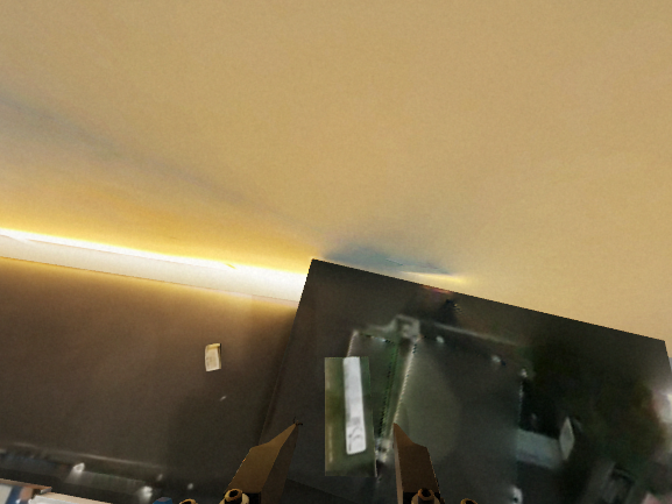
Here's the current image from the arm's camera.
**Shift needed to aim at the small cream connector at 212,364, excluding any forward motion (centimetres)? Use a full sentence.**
Depth aside, aligning with the small cream connector at 212,364 needs a move of 10 cm to the left and 1 cm up.

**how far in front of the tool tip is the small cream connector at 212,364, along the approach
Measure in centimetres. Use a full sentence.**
Counting only the direction the gripper points, the small cream connector at 212,364 is ahead of the jaw tips by 7 cm.

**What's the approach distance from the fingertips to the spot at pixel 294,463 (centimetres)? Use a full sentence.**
The axial distance from the jaws to the spot at pixel 294,463 is 1 cm.

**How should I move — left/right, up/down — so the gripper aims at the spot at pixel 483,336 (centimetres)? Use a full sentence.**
For the TCP to aim directly at the spot at pixel 483,336, the required in-plane correction is 9 cm to the right and 4 cm up.

